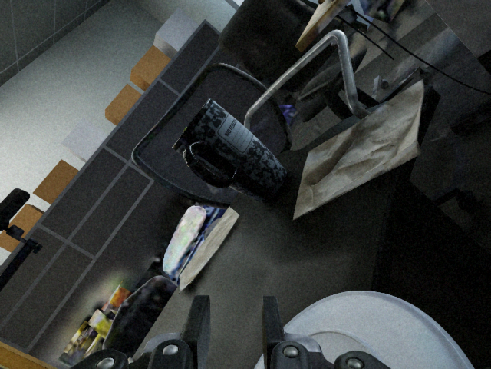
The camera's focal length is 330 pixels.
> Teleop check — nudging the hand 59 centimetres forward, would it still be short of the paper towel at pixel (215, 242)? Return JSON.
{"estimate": false}
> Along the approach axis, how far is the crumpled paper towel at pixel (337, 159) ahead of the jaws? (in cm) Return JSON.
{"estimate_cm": 23.2}
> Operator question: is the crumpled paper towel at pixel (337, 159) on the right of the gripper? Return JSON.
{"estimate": true}
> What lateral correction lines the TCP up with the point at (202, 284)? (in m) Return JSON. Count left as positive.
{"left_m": 0.062}
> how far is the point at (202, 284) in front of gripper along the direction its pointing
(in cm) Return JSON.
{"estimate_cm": 34.0}
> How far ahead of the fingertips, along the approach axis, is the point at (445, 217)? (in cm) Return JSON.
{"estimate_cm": 26.5}
